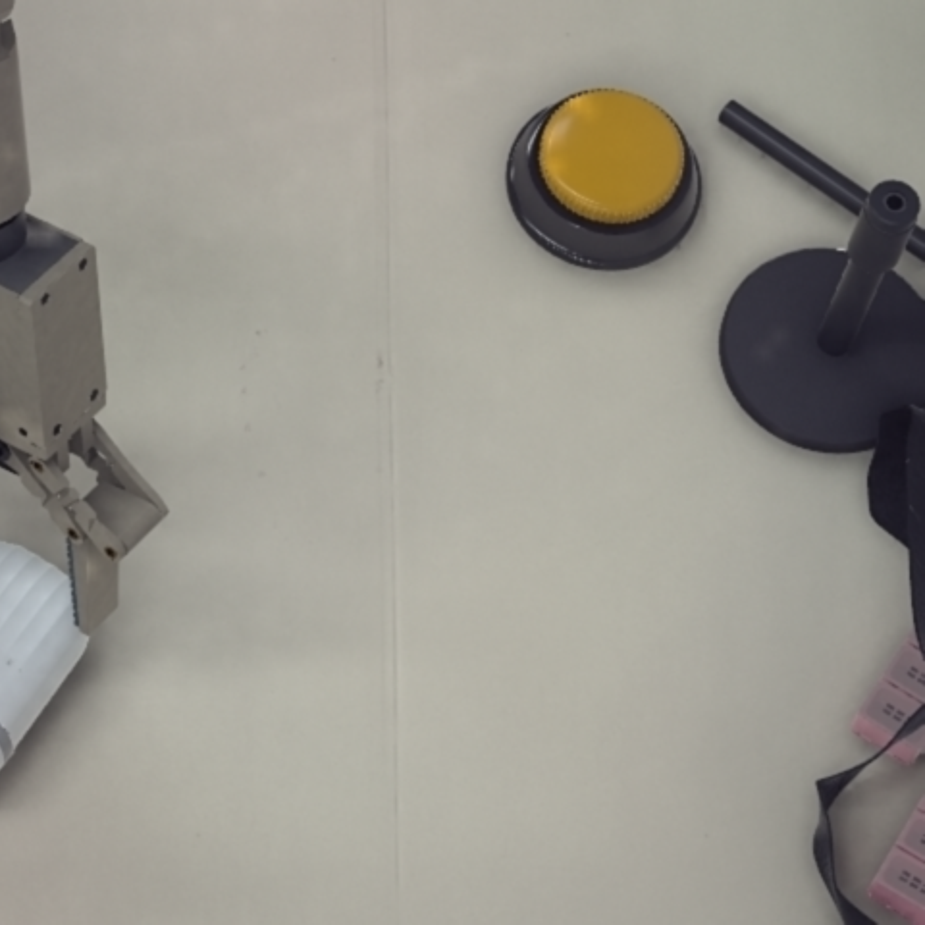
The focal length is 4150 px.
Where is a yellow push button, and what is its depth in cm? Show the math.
Position in the image: (617, 168)
Edges: (520, 223), (687, 140)
Span in pixels = √((687 - 520)² + (223 - 140)²) = 186 px
True span ≈ 8.2 cm
Distance = focal length × true span / span in pixels = 4150 × 8.2 / 186 = 183.0 cm
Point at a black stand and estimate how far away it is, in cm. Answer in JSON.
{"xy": [829, 374], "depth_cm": 178.8}
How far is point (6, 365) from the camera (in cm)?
155.8
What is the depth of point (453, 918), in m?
1.68
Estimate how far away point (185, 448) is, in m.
1.76
